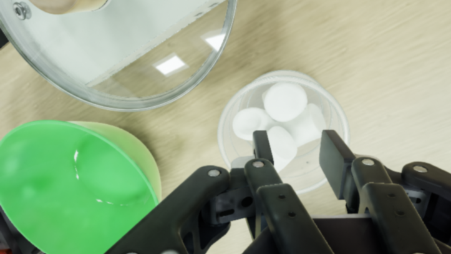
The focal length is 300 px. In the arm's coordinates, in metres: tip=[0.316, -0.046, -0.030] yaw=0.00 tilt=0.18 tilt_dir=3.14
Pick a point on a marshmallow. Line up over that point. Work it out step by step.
Marshmallow: at (287, 94)
Where the gripper would land: (293, 118)
Error right in the picture ≈ -0.005 m
Error up in the picture ≈ 0.018 m
Picture right, in the arm's axes = (cos(yaw), sin(yaw)) = (cos(0.00), sin(0.00)) = (1.000, 0.000)
Picture up, in the arm's axes = (-sin(yaw), cos(yaw)) = (0.000, 1.000)
Move = error right · picture right + error up · picture up = -0.005 · (1.000, 0.000) + 0.018 · (0.000, 1.000) = (-0.005, 0.018) m
New position = tip + move = (0.316, -0.046) + (-0.005, 0.018) = (0.311, -0.028) m
Length of the move = √((-0.005)² + 0.018²) = 0.019 m
Lined up before the move (within 0.02 m)? 0.019 < 0.02, so yes
